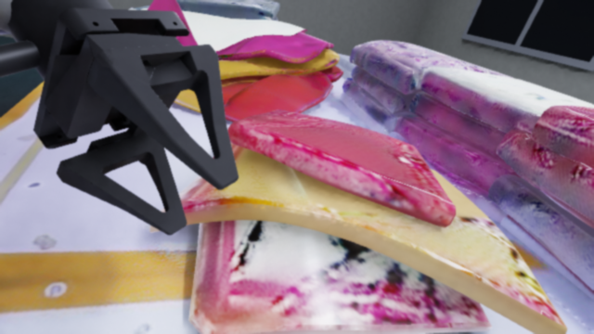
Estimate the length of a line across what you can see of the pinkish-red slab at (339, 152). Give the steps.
Actual size ≈ 20.8 cm
Edges: (244, 117), (446, 193)
Apparent size = √((446 - 244)² + (193 - 117)²) = 216 px
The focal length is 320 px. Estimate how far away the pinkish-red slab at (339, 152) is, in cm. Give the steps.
Distance = focal length · actual size / apparent size = 320 · 20.8 / 216 = 30.8 cm
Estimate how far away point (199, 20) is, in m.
0.970
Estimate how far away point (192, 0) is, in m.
1.098
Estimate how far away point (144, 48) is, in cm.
15.2
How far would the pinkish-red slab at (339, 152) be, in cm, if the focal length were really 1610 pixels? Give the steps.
Distance = focal length · actual size / apparent size = 1610 · 20.8 / 216 = 155.0 cm
